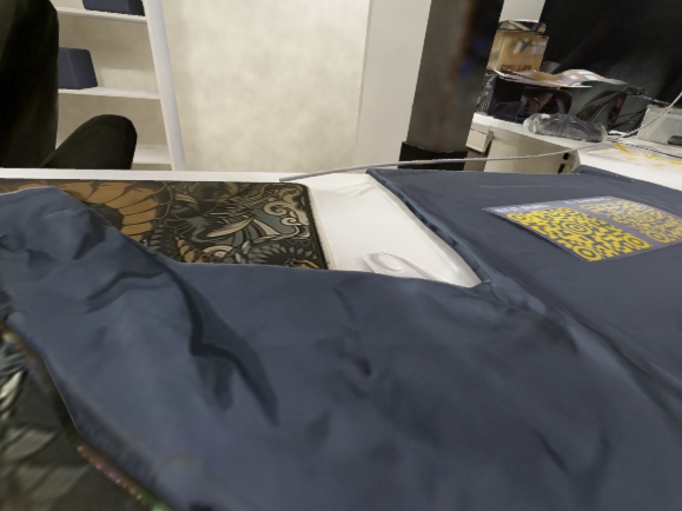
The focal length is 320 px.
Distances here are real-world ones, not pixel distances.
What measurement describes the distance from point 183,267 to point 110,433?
0.369ft

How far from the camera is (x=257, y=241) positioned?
27.3cm

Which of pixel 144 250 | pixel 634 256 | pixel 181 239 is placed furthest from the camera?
pixel 634 256

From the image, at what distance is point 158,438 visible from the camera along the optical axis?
0.120 metres

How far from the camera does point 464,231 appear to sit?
306 mm

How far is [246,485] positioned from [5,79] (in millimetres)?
594

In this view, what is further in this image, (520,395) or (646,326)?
(646,326)

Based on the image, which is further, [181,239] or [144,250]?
[181,239]

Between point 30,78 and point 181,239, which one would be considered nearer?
point 181,239

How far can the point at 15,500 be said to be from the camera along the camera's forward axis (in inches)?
4.30

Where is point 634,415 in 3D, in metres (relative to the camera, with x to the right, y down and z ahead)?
(0.135, 0.073, 0.151)

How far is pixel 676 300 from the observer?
23.4 centimetres

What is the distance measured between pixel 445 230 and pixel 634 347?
0.507 feet

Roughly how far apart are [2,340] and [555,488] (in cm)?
25.8

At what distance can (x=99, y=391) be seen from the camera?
0.443ft

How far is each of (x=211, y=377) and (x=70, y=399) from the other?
0.177 ft

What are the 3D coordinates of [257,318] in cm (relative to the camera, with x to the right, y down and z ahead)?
(-4.7, 3.5, 18.0)

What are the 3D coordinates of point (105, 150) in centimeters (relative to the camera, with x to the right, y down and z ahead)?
(-33.6, -15.1, 45.2)

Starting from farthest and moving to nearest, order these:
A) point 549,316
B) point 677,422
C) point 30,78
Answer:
point 30,78 → point 549,316 → point 677,422

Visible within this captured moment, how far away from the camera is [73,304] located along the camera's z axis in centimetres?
17.7

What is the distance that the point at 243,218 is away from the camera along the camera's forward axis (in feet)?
1.016

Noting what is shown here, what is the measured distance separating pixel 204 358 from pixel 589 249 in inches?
12.99

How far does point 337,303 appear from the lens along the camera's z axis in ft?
0.658
